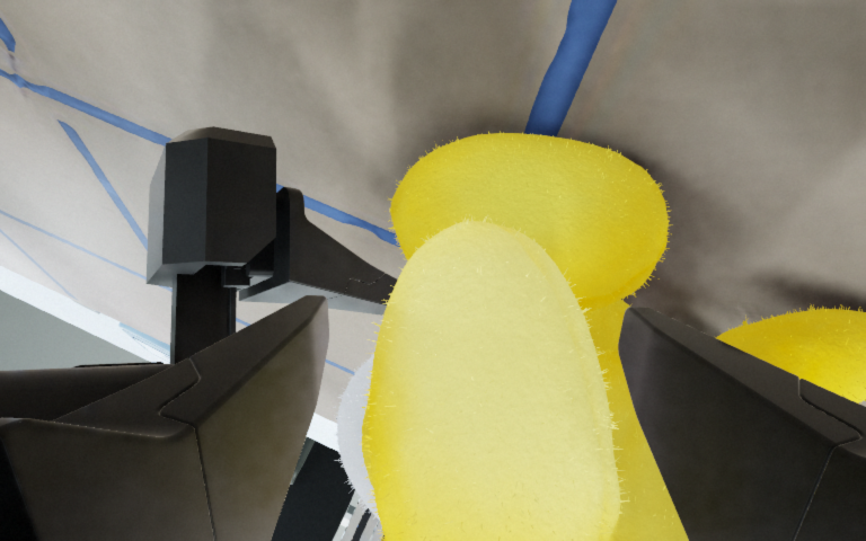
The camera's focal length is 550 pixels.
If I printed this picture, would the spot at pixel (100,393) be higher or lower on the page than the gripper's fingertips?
lower
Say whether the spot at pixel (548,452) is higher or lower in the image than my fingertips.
lower
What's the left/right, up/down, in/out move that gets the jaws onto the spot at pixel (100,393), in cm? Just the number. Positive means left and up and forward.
[9.1, -2.8, 1.5]
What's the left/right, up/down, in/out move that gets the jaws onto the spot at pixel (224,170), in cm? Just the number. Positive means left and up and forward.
[6.4, 1.9, 4.9]
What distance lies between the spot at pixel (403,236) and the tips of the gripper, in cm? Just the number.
6.3
